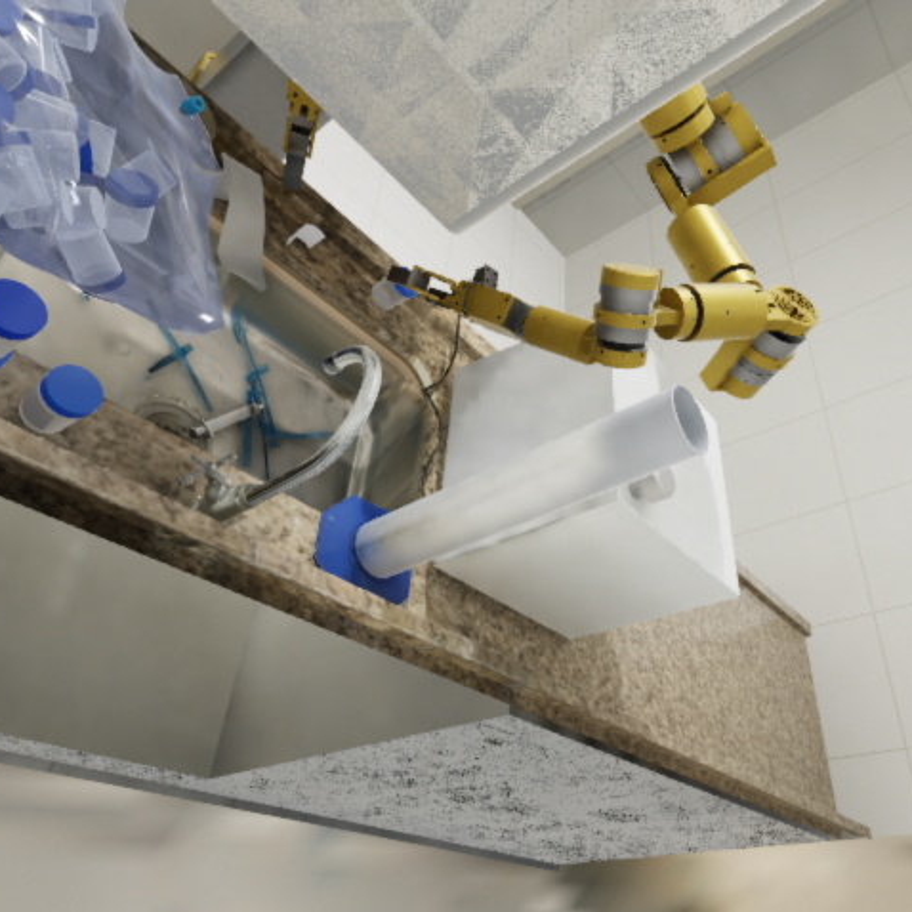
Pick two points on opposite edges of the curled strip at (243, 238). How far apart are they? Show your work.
Actual span ~ 15.6 cm
Edge pixels: (229, 156), (252, 285)
Span in the image = sqrt((252 - 229)**2 + (285 - 156)**2) = 131 px
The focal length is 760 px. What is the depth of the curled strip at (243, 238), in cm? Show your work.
Depth = focal length * actual span / span in the image = 760 * 15.6 / 131 = 90.5 cm
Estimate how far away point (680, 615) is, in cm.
158.3
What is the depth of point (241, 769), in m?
1.404
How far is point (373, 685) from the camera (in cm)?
129.4
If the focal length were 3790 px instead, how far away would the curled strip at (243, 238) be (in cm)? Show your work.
Depth = focal length * actual span / span in the image = 3790 * 15.6 / 131 = 451.3 cm
